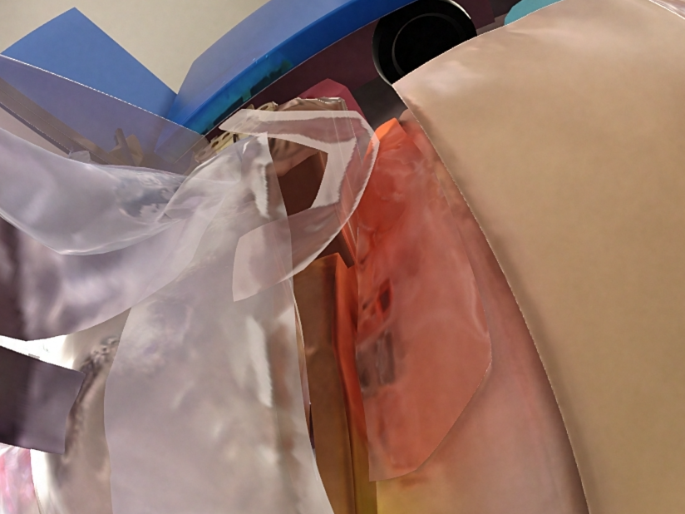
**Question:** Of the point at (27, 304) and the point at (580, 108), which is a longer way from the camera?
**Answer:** The point at (580, 108)

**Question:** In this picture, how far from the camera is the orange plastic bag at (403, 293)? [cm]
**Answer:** Roughly 17.8 centimeters

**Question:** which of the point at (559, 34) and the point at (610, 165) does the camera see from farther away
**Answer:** The point at (559, 34)

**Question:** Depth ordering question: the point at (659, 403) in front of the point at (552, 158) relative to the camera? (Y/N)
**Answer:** Y

